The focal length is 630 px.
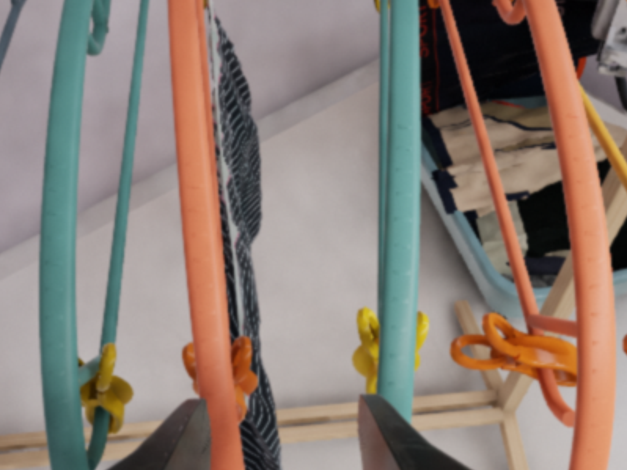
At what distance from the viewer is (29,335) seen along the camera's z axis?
70.5cm

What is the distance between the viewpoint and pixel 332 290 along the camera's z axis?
74.5 cm

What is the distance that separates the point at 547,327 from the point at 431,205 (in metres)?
0.624

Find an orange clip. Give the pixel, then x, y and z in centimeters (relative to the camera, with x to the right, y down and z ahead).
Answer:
(560, 356), at (8.4, 4.1, 22.1)

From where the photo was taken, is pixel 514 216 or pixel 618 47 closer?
pixel 618 47

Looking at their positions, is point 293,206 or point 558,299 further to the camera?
point 293,206

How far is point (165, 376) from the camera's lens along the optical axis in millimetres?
674

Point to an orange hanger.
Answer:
(209, 363)

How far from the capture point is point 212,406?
0.180 m

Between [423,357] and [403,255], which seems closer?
[403,255]

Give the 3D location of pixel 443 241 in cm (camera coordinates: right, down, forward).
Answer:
(16.1, 0.8, 79.1)

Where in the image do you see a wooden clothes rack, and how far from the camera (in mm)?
(517, 382), 552 mm

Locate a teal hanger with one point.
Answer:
(60, 140)

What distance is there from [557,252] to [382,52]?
1.482 ft

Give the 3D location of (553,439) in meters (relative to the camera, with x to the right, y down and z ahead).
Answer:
(0.235, 0.200, 0.633)

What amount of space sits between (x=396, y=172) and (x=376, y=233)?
61.3 centimetres

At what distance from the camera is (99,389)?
8.03 inches

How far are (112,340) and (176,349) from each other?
476mm

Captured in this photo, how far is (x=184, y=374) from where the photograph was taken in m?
0.675

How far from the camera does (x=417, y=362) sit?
0.216 meters

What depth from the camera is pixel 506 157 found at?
0.719 meters
